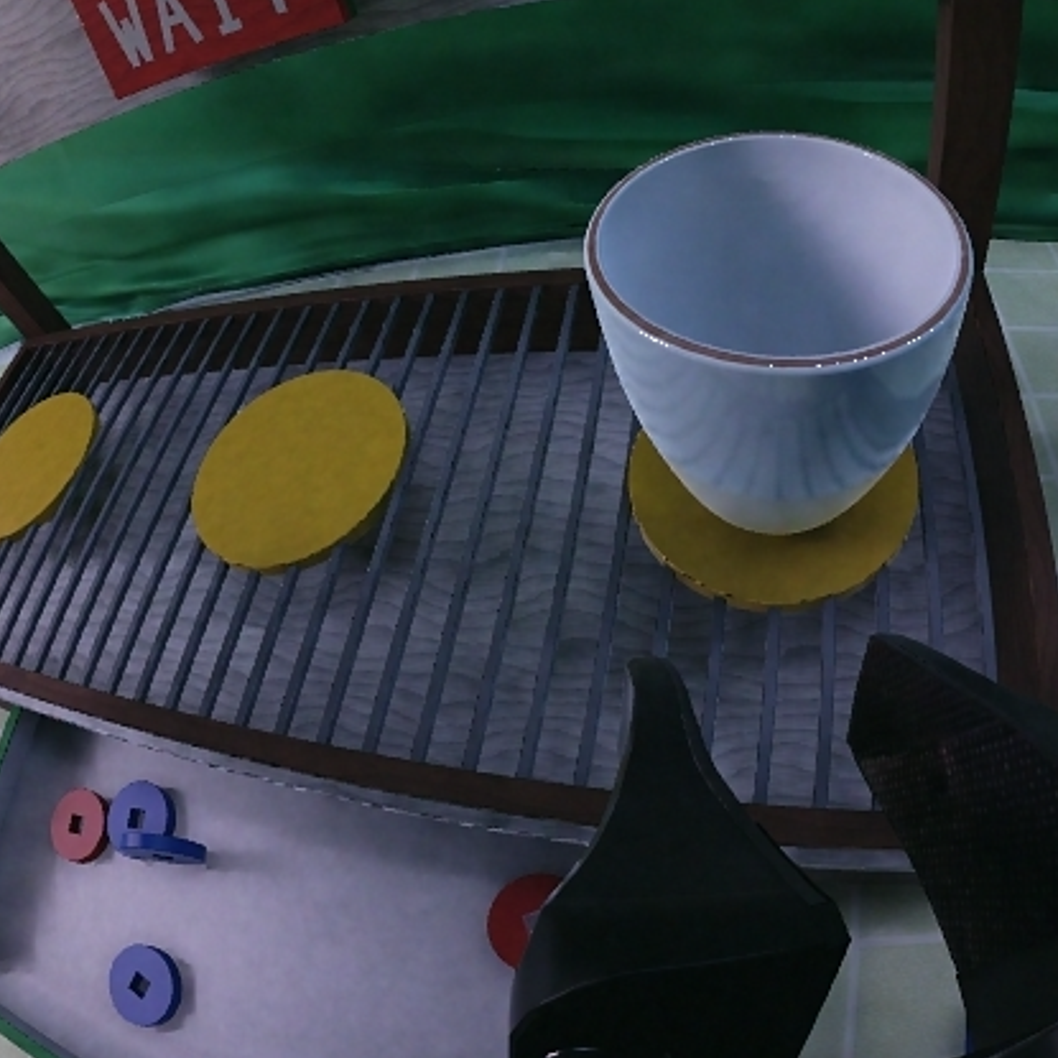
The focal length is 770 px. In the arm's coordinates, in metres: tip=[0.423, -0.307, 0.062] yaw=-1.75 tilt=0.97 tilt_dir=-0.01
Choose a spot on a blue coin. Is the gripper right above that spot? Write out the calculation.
Blue coin: at (136, 964)
Going straight down, the gripper lands at: (749, 786)
Gap right in the image ≈ -0.202 m
Gap up in the image ≈ -0.048 m
Image right, in the arm's axes = (cos(yaw), sin(yaw)) = (cos(-1.75), sin(-1.75)) = (-0.178, -0.984)
Image up, in the arm's axes = (-sin(yaw), cos(yaw)) = (0.984, -0.178)
Move = gap right × image right + gap up × image up = -0.202 × (-0.178, -0.984) + (-0.048) × (0.984, -0.178) = (-0.011, 0.207) m
Goal = tip + move = (0.423, -0.307) + (-0.011, 0.207) = (0.412, -0.100) m
Length of the move = √((-0.011)² + 0.207²) = 0.207 m
Lined up (within 0.02 m)? 0.207 ≥ 0.02, so no
